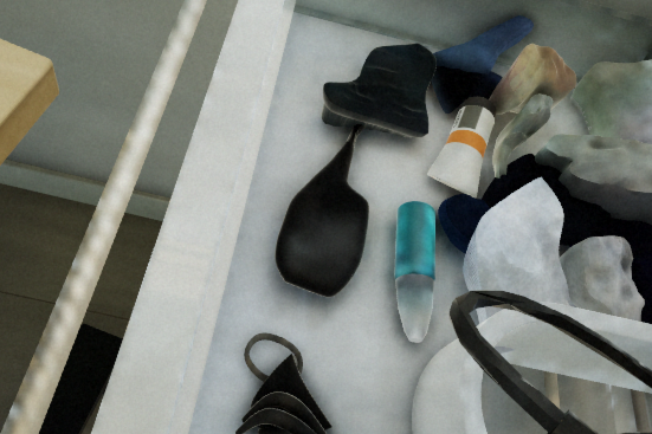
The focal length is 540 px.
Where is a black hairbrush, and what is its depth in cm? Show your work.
Position in the image: (329, 231)
Edge pixels: (295, 194), (369, 219)
Size in pixels = sqrt((369 - 295)^2 + (219 - 194)^2) = 78 px
Real size ≈ 5.3 cm
Depth = focal length * real size / size in pixels = 540 * 5.3 / 78 = 36.7 cm
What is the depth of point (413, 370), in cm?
34.2
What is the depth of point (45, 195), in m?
1.002
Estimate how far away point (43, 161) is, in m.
0.928
